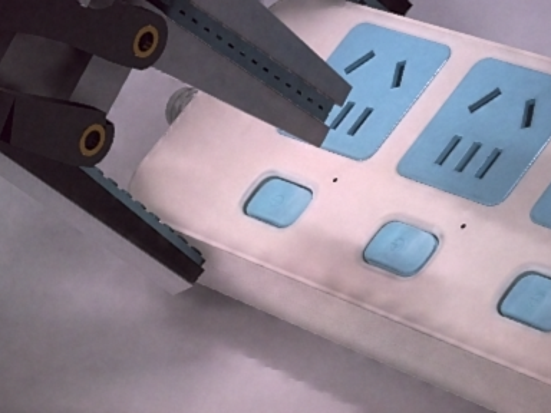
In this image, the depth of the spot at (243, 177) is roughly sixty centimetres.
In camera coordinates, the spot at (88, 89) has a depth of forty-eight centimetres.
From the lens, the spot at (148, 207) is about sixty-one centimetres away.
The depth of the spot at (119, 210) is sixty centimetres.
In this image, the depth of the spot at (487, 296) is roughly fifty-three centimetres.
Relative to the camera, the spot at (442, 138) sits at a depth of fifty-seven centimetres.
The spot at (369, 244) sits fifty-six centimetres from the camera.
